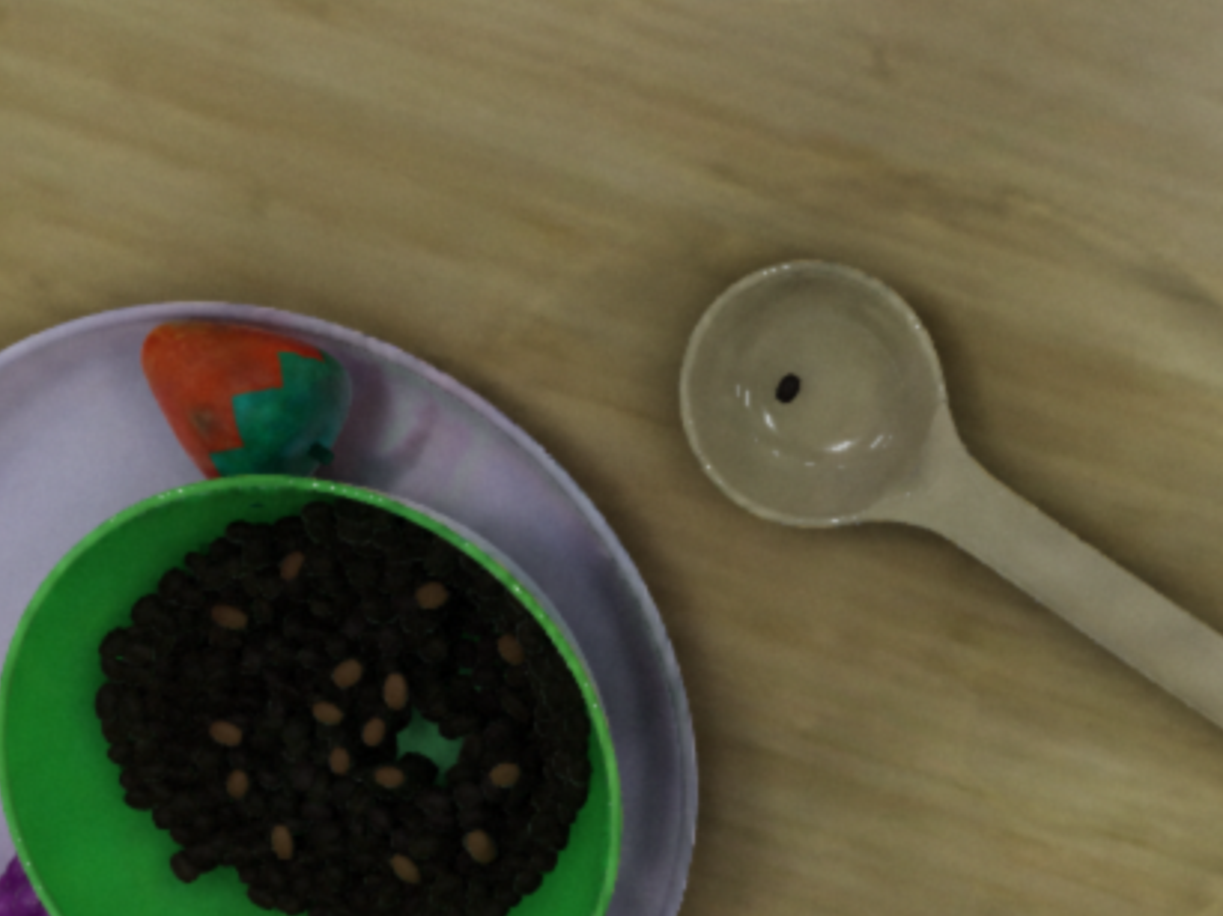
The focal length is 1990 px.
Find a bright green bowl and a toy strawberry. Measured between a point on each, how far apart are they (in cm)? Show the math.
Bright green bowl: pixel (147, 848), depth ≈ 53.3 cm
Toy strawberry: pixel (225, 404), depth ≈ 48.0 cm
Offset in the image plane ≈ 11.8 cm
Depth offset = 53.3 − 48.0 = 5.3 cm
Straight-line distance = √(offset in the image plane² + depth offset²) = √(11.8² + 5.3²) = 12.9 cm
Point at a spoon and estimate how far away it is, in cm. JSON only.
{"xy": [809, 317], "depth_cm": 49.5}
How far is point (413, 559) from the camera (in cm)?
50.9
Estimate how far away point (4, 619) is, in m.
0.556
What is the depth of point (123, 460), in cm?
53.5
